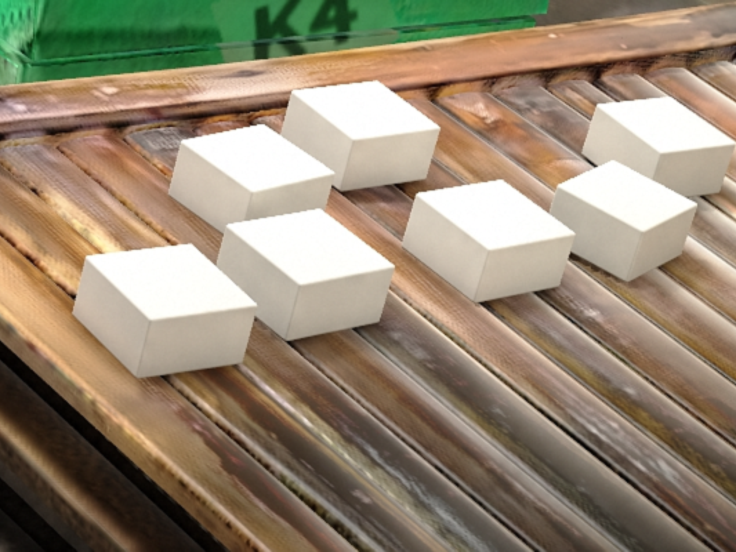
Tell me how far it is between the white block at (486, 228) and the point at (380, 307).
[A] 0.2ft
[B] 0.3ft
[A] 0.2ft

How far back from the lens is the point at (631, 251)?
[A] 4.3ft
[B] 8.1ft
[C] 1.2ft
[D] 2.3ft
[A] 4.3ft

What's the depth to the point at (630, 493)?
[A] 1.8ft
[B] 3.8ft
[B] 3.8ft

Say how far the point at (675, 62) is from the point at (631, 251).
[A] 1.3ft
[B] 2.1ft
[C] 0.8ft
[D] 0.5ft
[C] 0.8ft

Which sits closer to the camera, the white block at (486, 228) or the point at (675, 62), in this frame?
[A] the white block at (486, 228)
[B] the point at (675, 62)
[A] the white block at (486, 228)

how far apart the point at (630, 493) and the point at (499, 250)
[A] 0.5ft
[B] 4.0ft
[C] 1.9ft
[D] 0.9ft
[A] 0.5ft

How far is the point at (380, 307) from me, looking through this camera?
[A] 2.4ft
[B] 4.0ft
[B] 4.0ft

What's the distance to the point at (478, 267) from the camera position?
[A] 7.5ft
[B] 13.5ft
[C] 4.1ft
[C] 4.1ft

